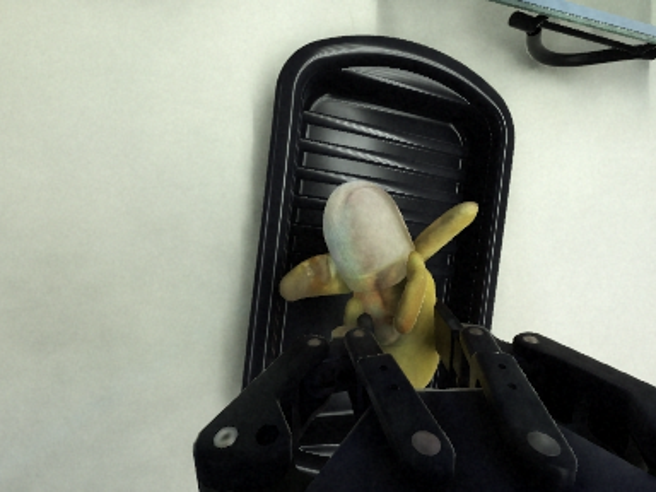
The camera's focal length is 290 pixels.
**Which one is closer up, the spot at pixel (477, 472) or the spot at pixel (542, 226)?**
spot at pixel (477, 472)

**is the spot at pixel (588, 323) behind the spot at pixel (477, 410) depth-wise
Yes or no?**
Yes.

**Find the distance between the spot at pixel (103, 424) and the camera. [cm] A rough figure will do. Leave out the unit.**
16

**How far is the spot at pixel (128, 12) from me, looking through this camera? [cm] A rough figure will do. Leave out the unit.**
15

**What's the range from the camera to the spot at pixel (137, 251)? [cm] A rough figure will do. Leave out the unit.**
16

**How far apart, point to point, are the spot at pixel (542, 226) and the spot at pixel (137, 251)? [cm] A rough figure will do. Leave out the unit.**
28

